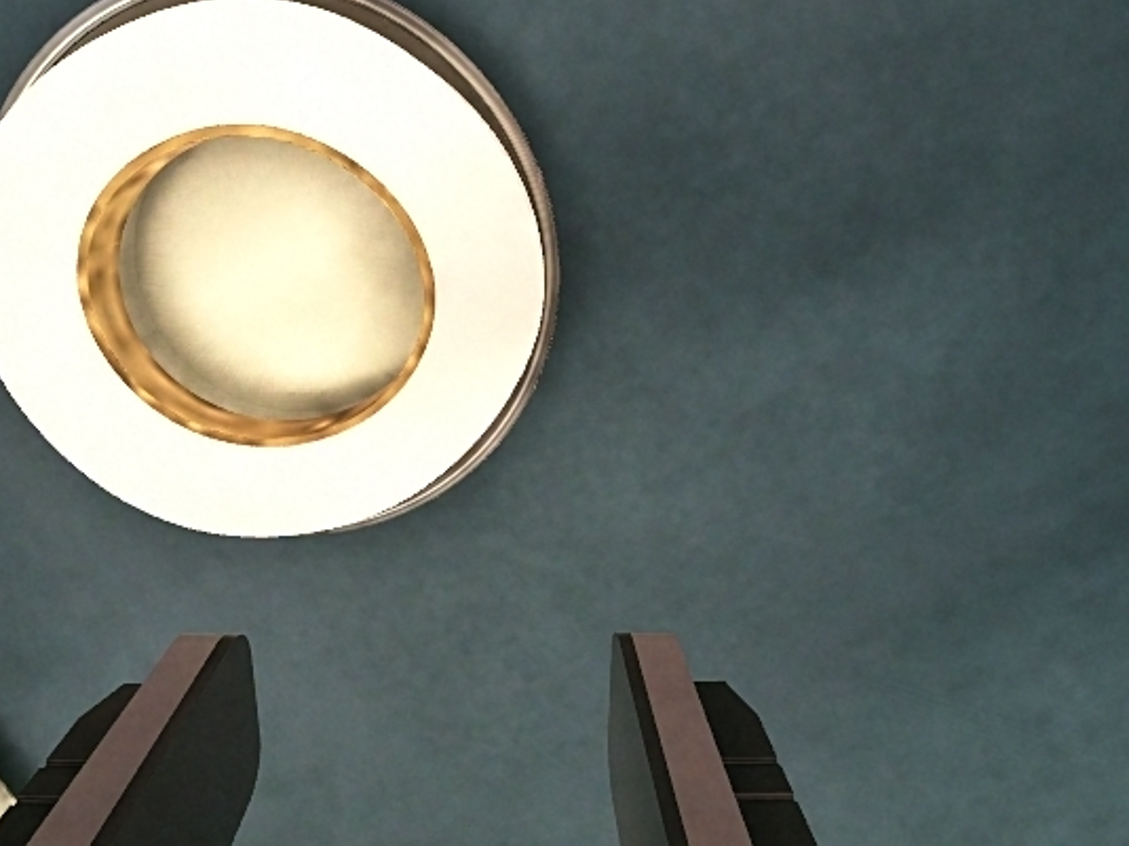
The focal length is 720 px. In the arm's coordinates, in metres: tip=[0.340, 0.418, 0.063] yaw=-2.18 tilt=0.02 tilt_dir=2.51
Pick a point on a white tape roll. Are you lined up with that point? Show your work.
White tape roll: pixel (176, 93)
Where the gripper would land: (471, 423)
Offset right in the image ≈ -0.061 m
Offset up in the image ≈ 0.074 m
Image right, in the arm's axes = (cos(yaw), sin(yaw)) = (cos(-2.18), sin(-2.18)) = (-0.572, -0.820)
Image up, in the arm's axes = (-sin(yaw), cos(yaw)) = (0.820, -0.572)
Move = offset right * image right + offset up * image up = -0.061 * (-0.572, -0.820) + 0.074 * (0.820, -0.572) = (0.096, 0.008) m
Target = tip + move = (0.340, 0.418) + (0.096, 0.008) = (0.436, 0.426) m
Length of the move = sqrt(0.096^2 + 0.008^2) = 0.096 m
Lined up (within 0.02 m)? 0.096 >= 0.02, so no
